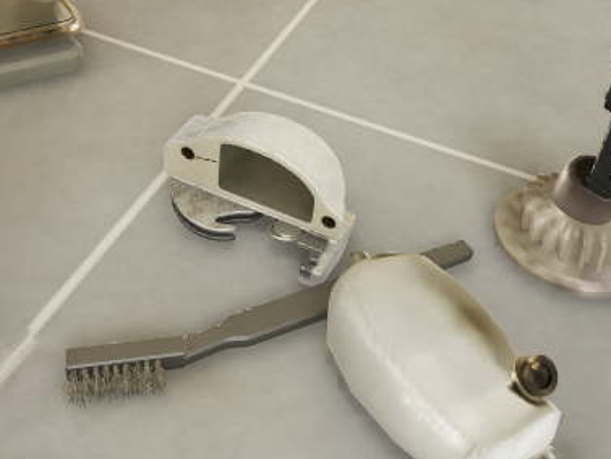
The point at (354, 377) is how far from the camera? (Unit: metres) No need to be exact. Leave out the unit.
0.29
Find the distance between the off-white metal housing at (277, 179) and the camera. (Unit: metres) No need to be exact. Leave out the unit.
0.37
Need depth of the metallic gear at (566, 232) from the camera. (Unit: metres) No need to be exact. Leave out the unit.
0.36
